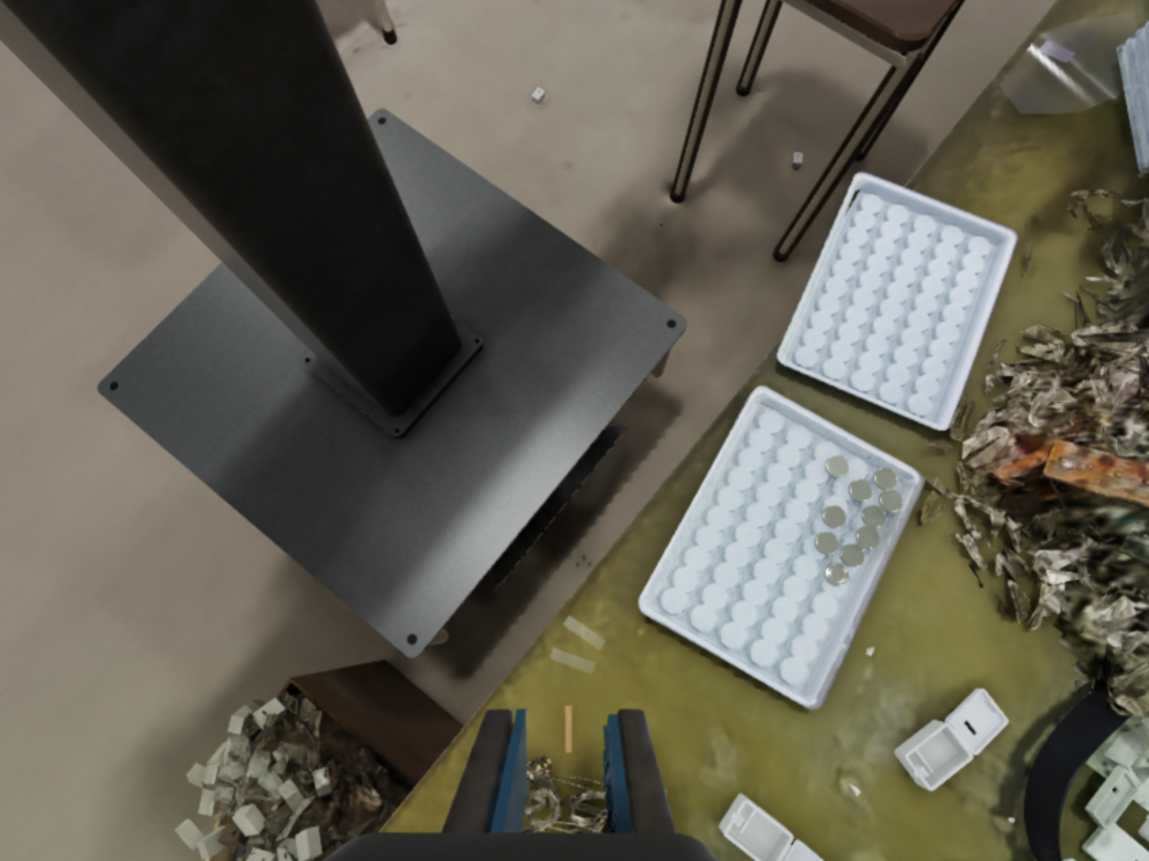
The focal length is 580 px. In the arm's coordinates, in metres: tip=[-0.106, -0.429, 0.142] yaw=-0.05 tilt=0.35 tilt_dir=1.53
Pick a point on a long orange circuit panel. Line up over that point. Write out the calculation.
Long orange circuit panel: at (1134, 461)
Going straight down, the gripper lands at: (574, 680)
Gap right in the image ≈ 0.243 m
Gap up in the image ≈ 0.096 m
Image right, in the arm's axes = (cos(yaw), sin(yaw)) = (cos(-0.05), sin(-0.05)) = (0.999, -0.050)
Image up, in the arm's axes = (-sin(yaw), cos(yaw)) = (0.050, 0.999)
Move = gap right × image right + gap up × image up = 0.243 × (0.999, -0.050) + 0.096 × (0.050, 0.999) = (0.248, 0.084) m
New position = tip + move = (-0.106, -0.429) + (0.248, 0.084) = (0.142, -0.345) m
Length of the move = √(0.248² + 0.084²) = 0.262 m
Lined up to begin with (within 0.02 m)? 0.262 ≥ 0.02, so no
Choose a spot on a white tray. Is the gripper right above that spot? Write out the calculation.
White tray: at (929, 283)
Going straight down, the gripper lands at: (574, 680)
Gap right in the image ≈ 0.197 m
Gap up in the image ≈ 0.212 m
Image right, in the arm's axes = (cos(yaw), sin(yaw)) = (cos(-0.05), sin(-0.05)) = (0.999, -0.050)
Image up, in the arm's axes = (-sin(yaw), cos(yaw)) = (0.050, 0.999)
Move = gap right × image right + gap up × image up = 0.197 × (0.999, -0.050) + 0.212 × (0.050, 0.999) = (0.207, 0.202) m
New position = tip + move = (-0.106, -0.429) + (0.207, 0.202) = (0.101, -0.227) m
Length of the move = √(0.207² + 0.202²) = 0.289 m
Lined up (within 0.02 m)? 0.289 ≥ 0.02, so no
